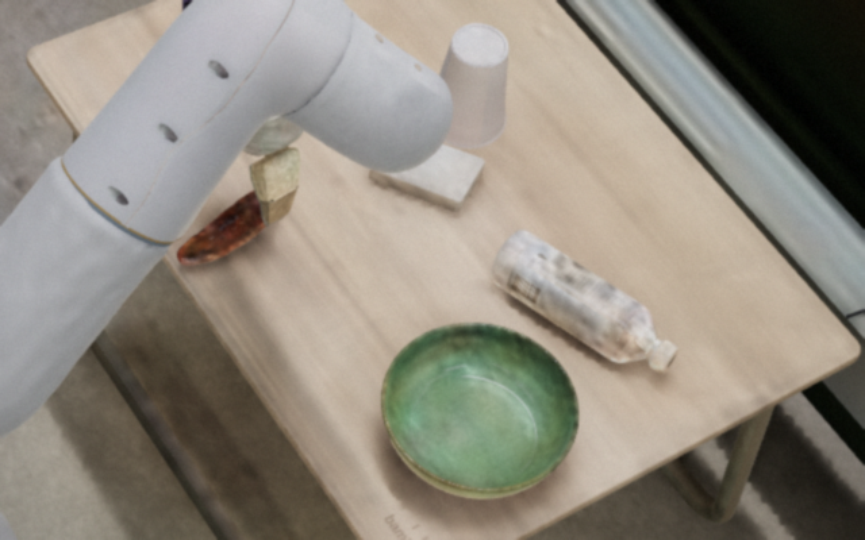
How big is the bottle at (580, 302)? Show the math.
Physical size ≈ 19.8 cm
Edge pixels: (498, 249), (656, 351)
Apparent size = √((656 − 498)² + (351 − 249)²) = 188 px
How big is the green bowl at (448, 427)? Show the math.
Physical size ≈ 19.4 cm
Edge pixels: (410, 341), (545, 476)
Apparent size = √((545 − 410)² + (476 − 341)²) = 191 px
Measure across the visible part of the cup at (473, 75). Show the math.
Physical size ≈ 14.5 cm
Edge pixels: (473, 23), (473, 148)
Apparent size = 148 − 23 = 125 px
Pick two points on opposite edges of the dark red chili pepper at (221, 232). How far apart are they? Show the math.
Physical size ≈ 3.9 cm
Edge pixels: (212, 220), (234, 249)
Apparent size = √((234 − 212)² + (249 − 220)²) = 36 px
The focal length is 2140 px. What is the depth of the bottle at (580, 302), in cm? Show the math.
Depth = focal length × physical size ÷ apparent size = 2140 × 19.8 ÷ 188 = 225.4 cm
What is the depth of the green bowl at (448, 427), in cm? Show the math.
Depth = focal length × physical size ÷ apparent size = 2140 × 19.4 ÷ 191 = 217.4 cm
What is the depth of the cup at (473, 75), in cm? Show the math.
Depth = focal length × physical size ÷ apparent size = 2140 × 14.5 ÷ 125 = 248.2 cm
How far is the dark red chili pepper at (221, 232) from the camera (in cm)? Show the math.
Depth = focal length × physical size ÷ apparent size = 2140 × 3.9 ÷ 36 = 231.8 cm
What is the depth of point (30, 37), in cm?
303.2
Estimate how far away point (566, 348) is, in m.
2.27
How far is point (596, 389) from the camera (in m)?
2.25
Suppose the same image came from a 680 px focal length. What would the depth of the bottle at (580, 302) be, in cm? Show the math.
Depth = focal length × physical size ÷ apparent size = 680 × 19.8 ÷ 188 = 71.6 cm
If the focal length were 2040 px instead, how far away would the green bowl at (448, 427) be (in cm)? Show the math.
Depth = focal length × physical size ÷ apparent size = 2040 × 19.4 ÷ 191 = 207.2 cm
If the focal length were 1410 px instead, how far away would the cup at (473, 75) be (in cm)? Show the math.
Depth = focal length × physical size ÷ apparent size = 1410 × 14.5 ÷ 125 = 163.6 cm
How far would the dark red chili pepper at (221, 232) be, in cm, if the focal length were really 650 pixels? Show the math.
Depth = focal length × physical size ÷ apparent size = 650 × 3.9 ÷ 36 = 70.4 cm
